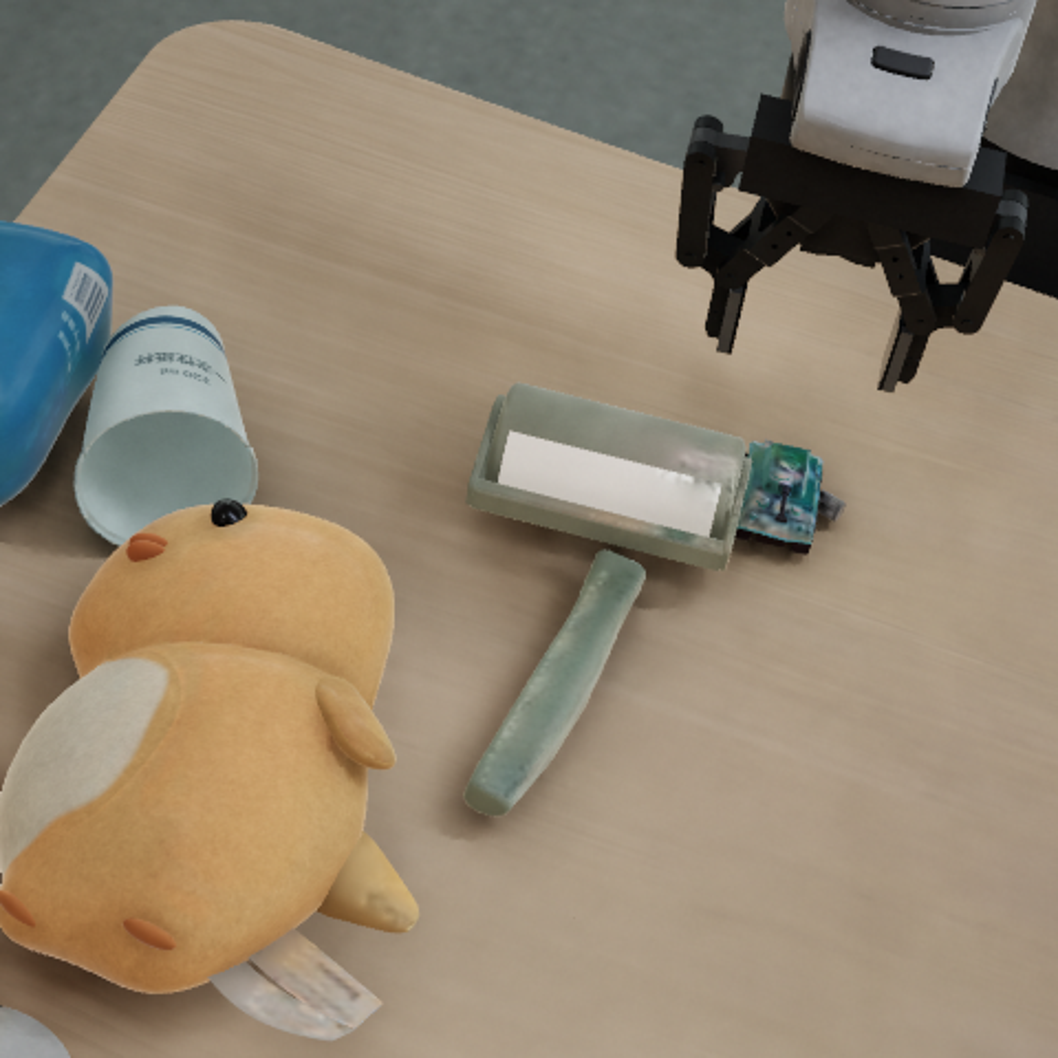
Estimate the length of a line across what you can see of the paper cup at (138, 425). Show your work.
Real span ≈ 6.6 cm
Opposite edges: (83, 442), (235, 398)
Apparent span = √((235 − 83)² + (442 − 398)²) = 158 px
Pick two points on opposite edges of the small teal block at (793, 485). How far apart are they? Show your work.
Real span ≈ 4.4 cm
Opposite edges: (779, 546), (802, 449)
Apparent span = √((802 − 779)² + (546 − 449)²) = 100 px
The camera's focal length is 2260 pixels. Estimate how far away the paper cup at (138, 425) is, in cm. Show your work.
Distance from the camera = focal length × real span / apparent span = 2260 × 6.6 / 158 = 94.4 cm
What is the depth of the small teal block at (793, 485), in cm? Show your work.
Distance from the camera = focal length × real span / apparent span = 2260 × 4.4 / 100 = 99.4 cm
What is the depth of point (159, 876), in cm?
75.1
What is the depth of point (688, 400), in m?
1.041
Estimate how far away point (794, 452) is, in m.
0.990
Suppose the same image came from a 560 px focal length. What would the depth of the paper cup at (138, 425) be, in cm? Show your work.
Distance from the camera = focal length × real span / apparent span = 560 × 6.6 / 158 = 23.4 cm
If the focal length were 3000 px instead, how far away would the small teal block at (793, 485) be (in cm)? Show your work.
Distance from the camera = focal length × real span / apparent span = 3000 × 4.4 / 100 = 132.0 cm
